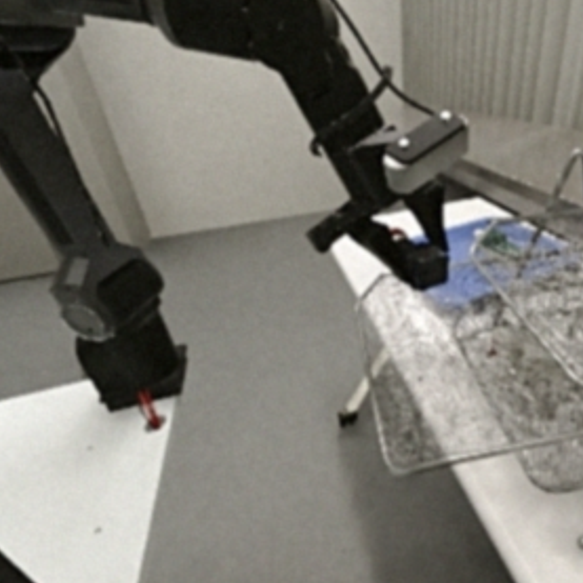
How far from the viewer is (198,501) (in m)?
1.304

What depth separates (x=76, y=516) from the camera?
447 millimetres

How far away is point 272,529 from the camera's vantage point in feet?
3.814

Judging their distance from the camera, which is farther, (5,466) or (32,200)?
(5,466)

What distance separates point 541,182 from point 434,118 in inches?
29.39

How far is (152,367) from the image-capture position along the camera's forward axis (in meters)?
0.538

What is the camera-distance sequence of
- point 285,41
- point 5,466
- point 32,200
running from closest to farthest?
point 285,41 → point 32,200 → point 5,466

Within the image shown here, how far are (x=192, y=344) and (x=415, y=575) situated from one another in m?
1.396

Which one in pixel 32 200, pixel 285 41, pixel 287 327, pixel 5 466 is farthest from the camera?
pixel 287 327

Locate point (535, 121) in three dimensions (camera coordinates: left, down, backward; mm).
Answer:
(-1121, -776, -1414)

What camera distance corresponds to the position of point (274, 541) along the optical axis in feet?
3.714

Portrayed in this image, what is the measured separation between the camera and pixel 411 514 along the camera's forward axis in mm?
1069

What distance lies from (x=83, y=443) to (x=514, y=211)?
0.999m

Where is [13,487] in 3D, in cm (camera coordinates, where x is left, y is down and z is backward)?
(27.0, 20.3, -50.0)

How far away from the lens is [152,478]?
0.460 metres

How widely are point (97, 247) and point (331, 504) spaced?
1037mm

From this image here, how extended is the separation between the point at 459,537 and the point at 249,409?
868mm

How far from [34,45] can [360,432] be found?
1299mm

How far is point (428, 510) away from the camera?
41.84 inches

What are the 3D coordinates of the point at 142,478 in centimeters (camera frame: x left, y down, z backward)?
(13.9, 19.5, -46.4)

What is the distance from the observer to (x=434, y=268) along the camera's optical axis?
0.320 meters

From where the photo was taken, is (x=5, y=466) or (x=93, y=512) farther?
(x=5, y=466)
